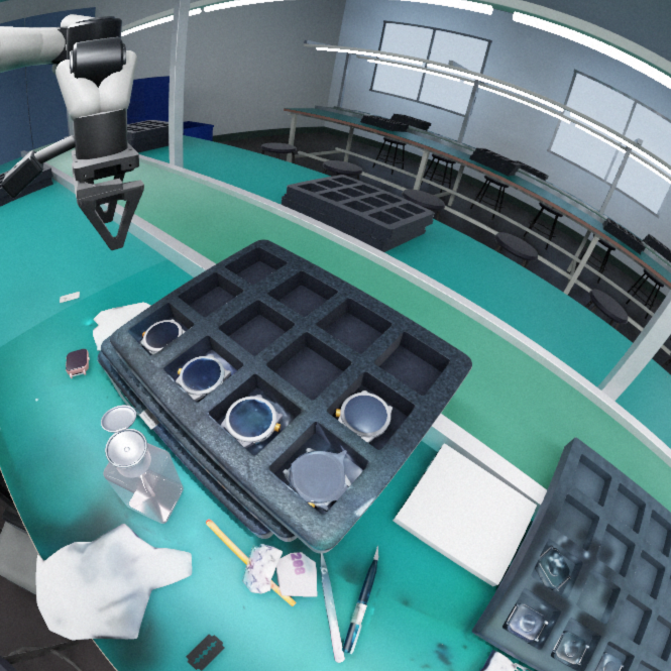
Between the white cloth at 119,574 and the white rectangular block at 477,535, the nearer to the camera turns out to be the white cloth.
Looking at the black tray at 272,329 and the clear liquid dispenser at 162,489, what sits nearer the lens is the clear liquid dispenser.
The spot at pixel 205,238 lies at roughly 31.0 inches from the camera.
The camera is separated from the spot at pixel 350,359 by 15.1 inches.
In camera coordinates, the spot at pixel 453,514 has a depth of 15.3 inches.
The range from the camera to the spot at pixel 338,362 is 15.8 inches.
